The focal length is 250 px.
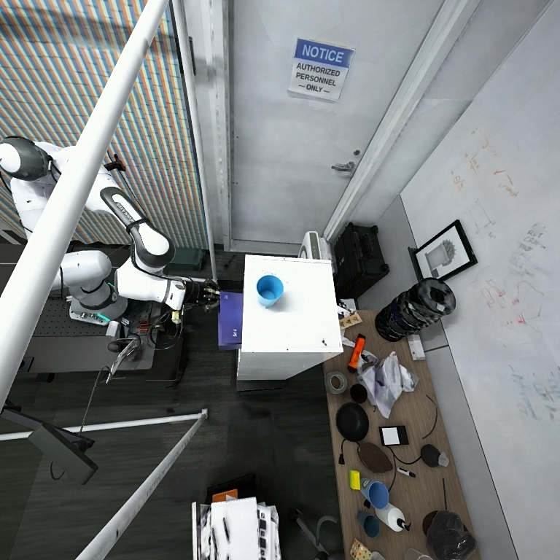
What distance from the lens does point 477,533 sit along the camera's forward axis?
1144 mm

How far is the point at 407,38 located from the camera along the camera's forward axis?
113.5 centimetres

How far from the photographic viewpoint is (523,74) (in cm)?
103.6

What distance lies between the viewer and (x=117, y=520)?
0.46 m

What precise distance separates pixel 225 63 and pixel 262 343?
1.24m

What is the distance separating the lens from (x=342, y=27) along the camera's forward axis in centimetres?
109.5

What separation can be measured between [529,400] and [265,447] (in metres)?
1.52

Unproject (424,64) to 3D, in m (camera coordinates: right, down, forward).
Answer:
(0.663, -0.992, 1.146)

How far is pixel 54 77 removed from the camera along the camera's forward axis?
3.438 feet

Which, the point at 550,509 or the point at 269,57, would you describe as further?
the point at 269,57

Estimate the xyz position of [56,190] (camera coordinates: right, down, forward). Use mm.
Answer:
(-270, -108, 301)

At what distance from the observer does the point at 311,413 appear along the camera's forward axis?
191.4 cm

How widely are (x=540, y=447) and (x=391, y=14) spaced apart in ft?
5.99

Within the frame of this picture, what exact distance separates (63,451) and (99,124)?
0.69m

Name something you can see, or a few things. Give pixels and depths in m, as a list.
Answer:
- plastic bag (385,389): 1.294 m
- filament spool (421,324): 1.275 m
- white shelf cabinet (272,333): 0.718 m
- framed drawing (445,249): 1.361 m

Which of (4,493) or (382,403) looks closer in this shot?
(382,403)

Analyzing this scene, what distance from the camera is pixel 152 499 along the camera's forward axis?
1554 millimetres

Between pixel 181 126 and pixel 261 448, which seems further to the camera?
pixel 261 448
